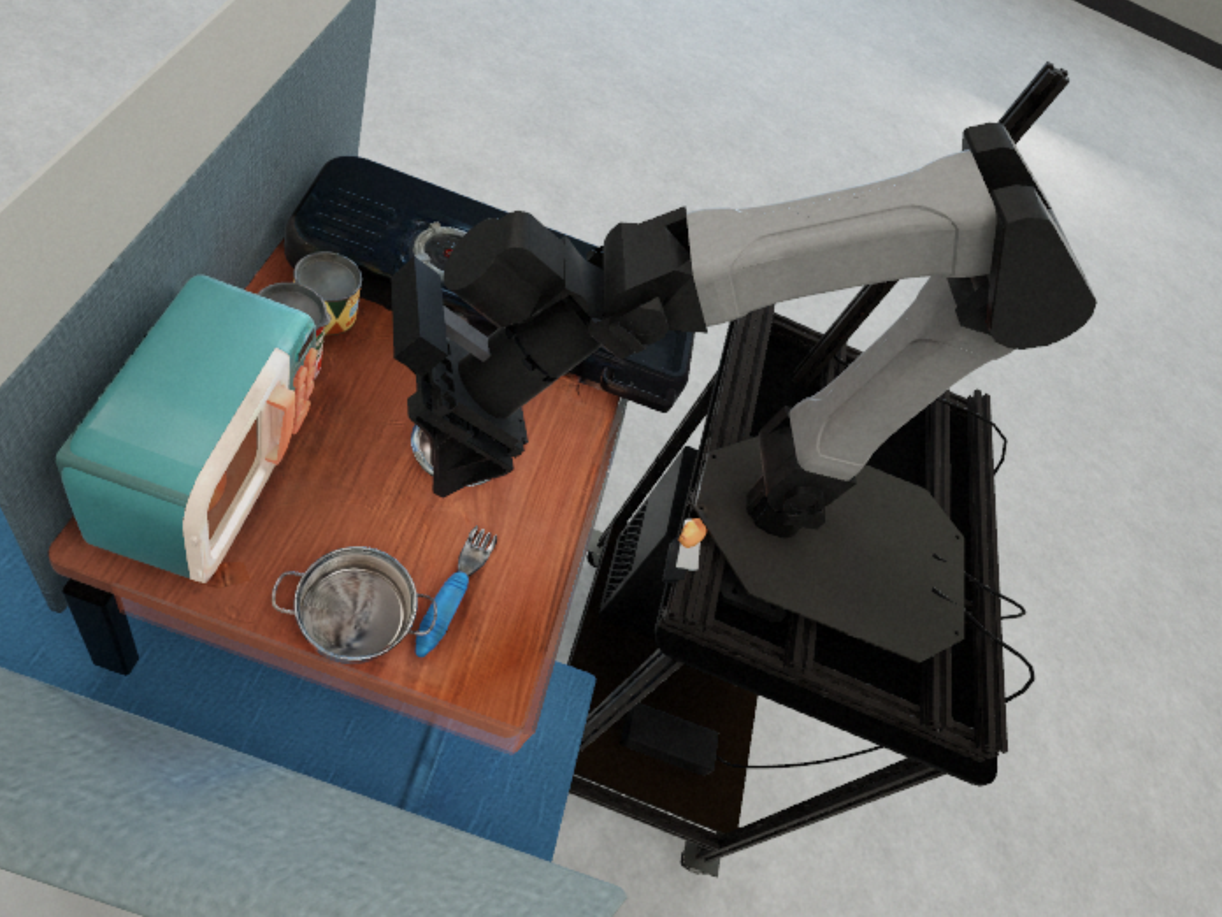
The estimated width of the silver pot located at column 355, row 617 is 4 in.
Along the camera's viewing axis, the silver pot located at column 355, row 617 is 28 in out.
